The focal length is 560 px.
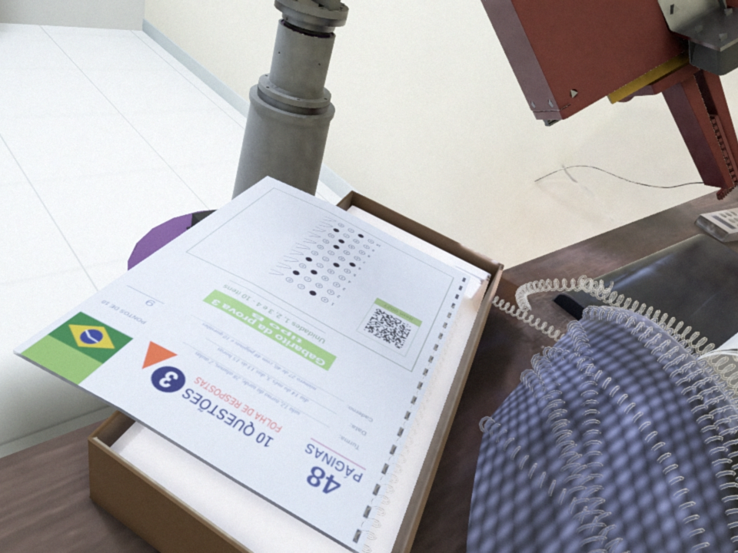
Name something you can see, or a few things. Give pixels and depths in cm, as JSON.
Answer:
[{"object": "white printed paper", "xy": [268, 296], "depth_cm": 37.5}, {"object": "loose spiral coil", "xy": [736, 374], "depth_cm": 35.5}]

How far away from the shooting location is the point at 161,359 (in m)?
0.305

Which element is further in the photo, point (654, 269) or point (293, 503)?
point (654, 269)

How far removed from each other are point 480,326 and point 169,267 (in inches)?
8.93

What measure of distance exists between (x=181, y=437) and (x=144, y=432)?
2.4cm

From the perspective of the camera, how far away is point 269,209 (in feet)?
1.513

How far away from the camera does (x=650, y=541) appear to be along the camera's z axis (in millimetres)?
263

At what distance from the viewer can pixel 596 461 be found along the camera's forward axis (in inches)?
11.47

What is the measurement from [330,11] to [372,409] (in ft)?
2.474

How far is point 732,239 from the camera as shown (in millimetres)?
844

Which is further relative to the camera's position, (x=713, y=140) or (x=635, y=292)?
(x=635, y=292)

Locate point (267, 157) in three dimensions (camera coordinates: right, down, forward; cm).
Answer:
(-18.8, -21.9, 101.0)

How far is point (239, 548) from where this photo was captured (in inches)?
9.43

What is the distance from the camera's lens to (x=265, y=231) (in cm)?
43.3

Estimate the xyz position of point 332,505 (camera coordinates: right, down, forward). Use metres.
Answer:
(-0.018, 0.114, 0.275)

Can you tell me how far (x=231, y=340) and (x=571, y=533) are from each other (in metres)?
0.209

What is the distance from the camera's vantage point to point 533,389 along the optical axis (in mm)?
330

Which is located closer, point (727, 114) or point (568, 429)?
point (568, 429)
